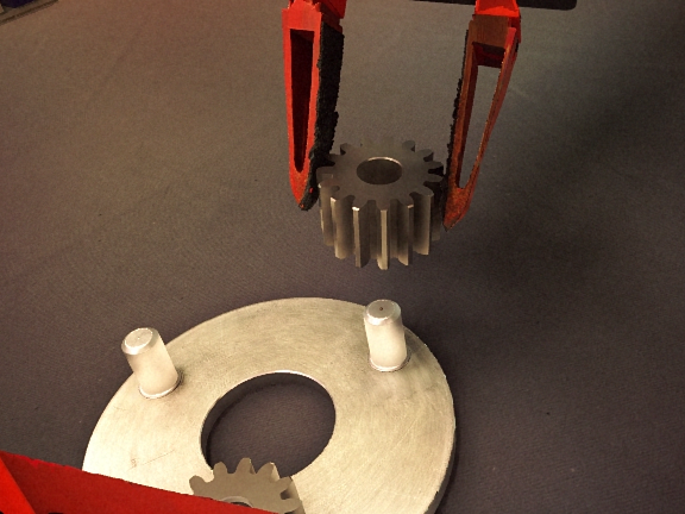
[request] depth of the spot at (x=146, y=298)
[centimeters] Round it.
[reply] about 34 cm
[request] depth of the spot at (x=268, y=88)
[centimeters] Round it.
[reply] about 51 cm
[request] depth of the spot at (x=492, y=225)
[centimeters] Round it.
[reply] about 34 cm
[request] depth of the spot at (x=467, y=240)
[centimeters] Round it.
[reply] about 33 cm
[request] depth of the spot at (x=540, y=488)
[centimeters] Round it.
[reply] about 22 cm
